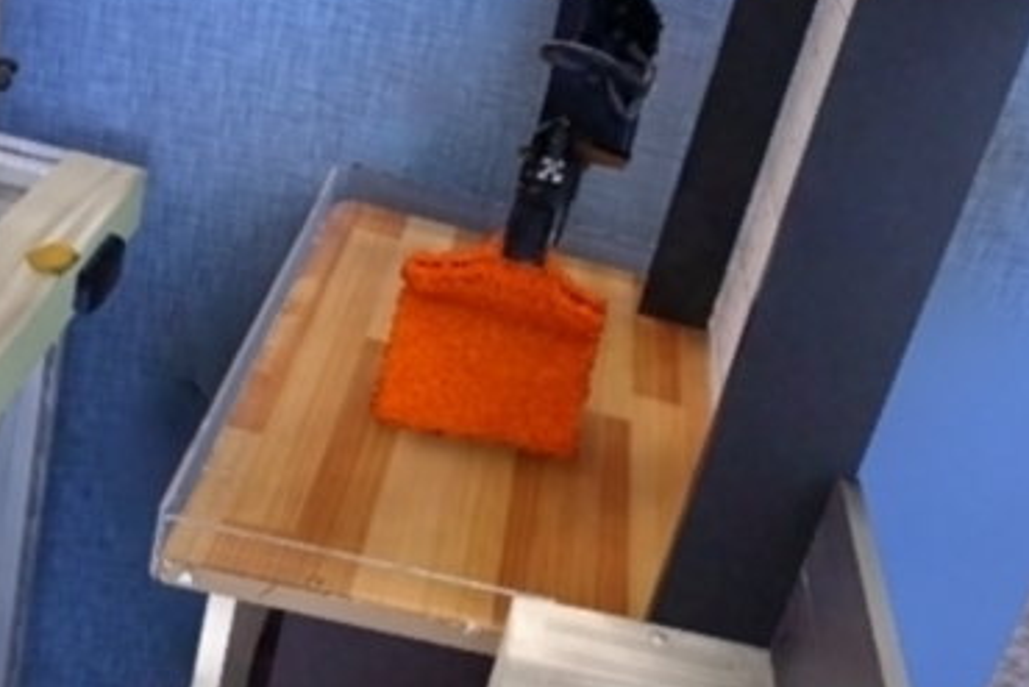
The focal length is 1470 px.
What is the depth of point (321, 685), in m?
0.631
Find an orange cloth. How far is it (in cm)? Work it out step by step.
Location: (493, 324)
Endpoints: (395, 315), (591, 359)
Size in pixels = sqrt((591 - 395)^2 + (359 - 315)^2) = 201 px
True size ≈ 10.1 cm
Distance = focal length * true size / size in pixels = 1470 * 10.1 / 201 = 73.9 cm
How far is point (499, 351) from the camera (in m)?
0.743
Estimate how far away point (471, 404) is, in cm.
73.7
